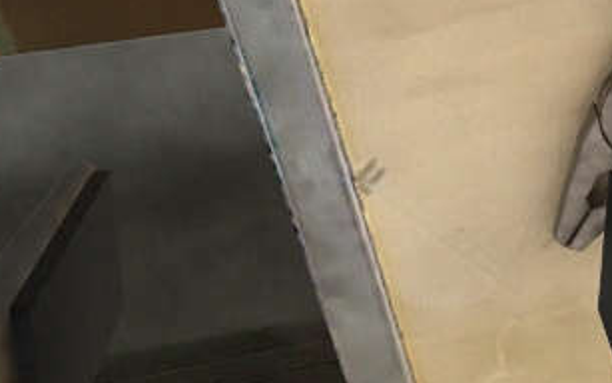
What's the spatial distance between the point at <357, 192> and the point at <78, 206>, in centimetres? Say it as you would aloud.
Twenty centimetres.

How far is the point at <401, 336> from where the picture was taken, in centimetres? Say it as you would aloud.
Forty-one centimetres.

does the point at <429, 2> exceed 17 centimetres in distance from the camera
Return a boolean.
True

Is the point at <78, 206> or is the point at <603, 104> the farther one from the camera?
The point at <603, 104>.

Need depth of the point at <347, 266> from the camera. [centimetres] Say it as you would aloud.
Forty centimetres.

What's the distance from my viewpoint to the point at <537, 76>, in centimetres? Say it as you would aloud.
Thirty-six centimetres.

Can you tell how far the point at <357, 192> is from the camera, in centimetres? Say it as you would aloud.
Thirty-eight centimetres.

